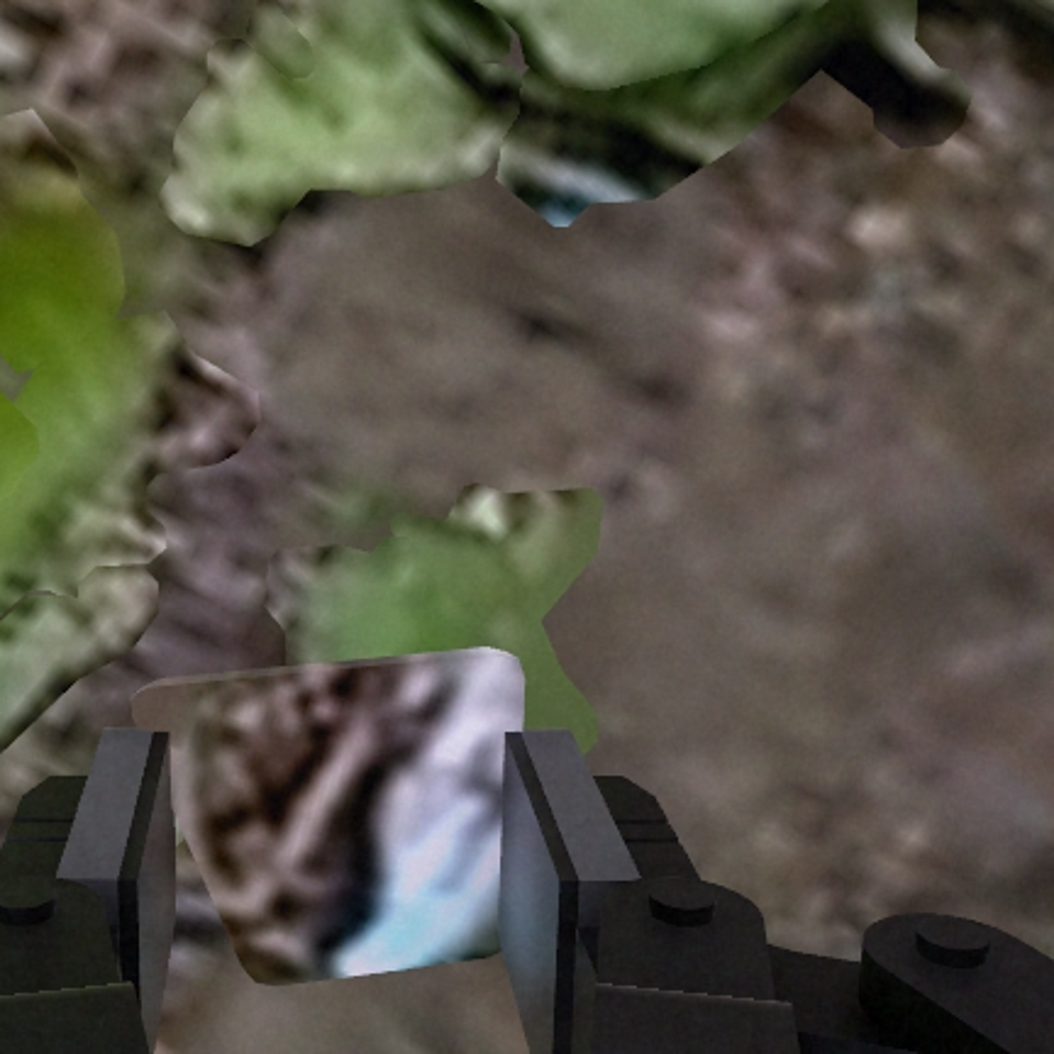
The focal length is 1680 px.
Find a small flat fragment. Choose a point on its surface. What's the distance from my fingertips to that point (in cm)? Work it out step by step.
Where the fingertips would meet: pixel (337, 843), depth: about 16.6 cm
Small flat fragment: pixel (364, 847), depth: about 16.4 cm
Ahead = object depth - fingertip depth = 16.4 - 16.6 = -0.2 cm
Right of the fingertips: about 0.3 cm
Down from the fingertips: about 0.0 cm
Straight-line distance = sqrt(ahead^2 + right^2 + down^2) = sqrt((-0.2)^2 + 0.3^2 + 0.0^2) = 0.4 cm
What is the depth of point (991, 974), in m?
0.12
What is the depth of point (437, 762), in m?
0.17
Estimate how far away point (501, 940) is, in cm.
16.8
